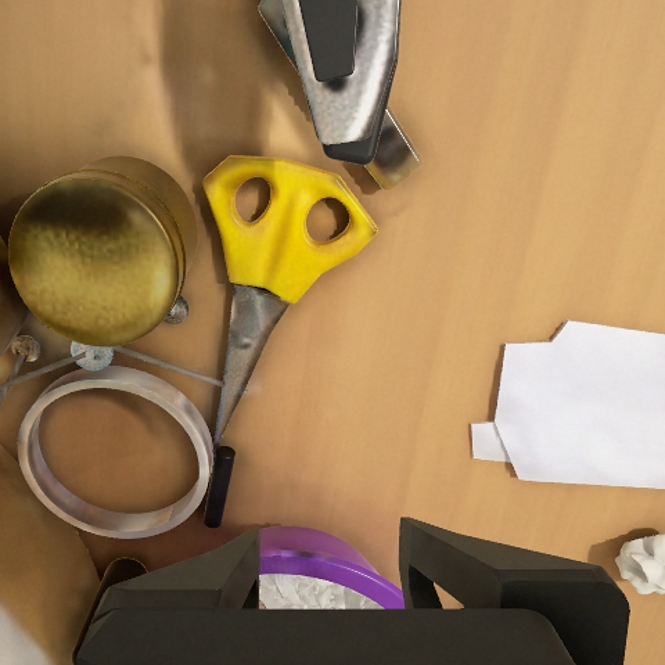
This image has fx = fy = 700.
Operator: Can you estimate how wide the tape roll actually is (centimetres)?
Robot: Around 9.5 cm, I'd say.
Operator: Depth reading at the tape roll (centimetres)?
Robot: Maybe 33.4 cm.
